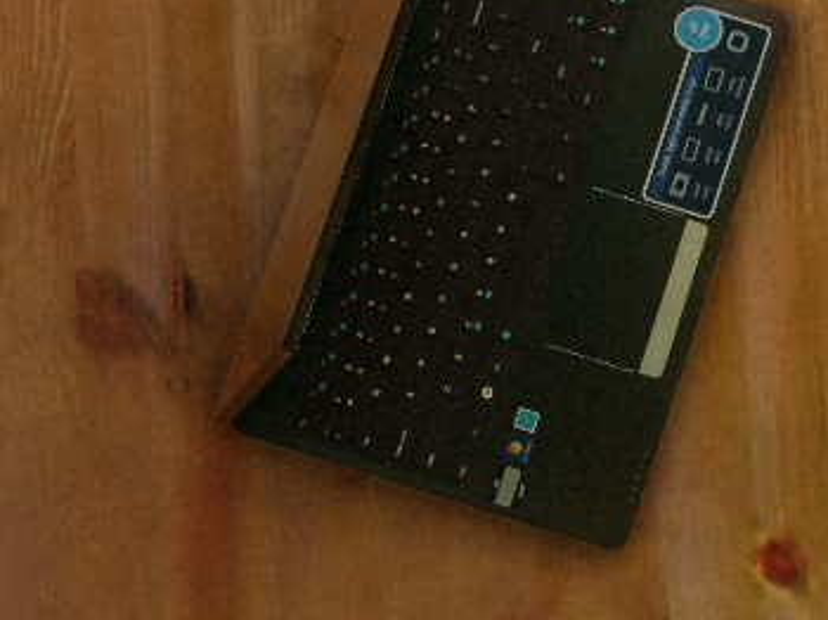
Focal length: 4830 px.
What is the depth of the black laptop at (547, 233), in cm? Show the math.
Physical span ≈ 21.6 cm
Opposite edges: (305, 156), (709, 286)
Apparent span = √((709 − 305)² + (286 − 156)²) = 424 px
Depth = focal length × physical span ÷ apparent span = 4830 × 21.6 ÷ 424 = 246.1 cm
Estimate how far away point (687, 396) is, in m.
2.398
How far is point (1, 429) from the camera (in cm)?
240.7
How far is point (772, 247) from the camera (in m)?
2.421
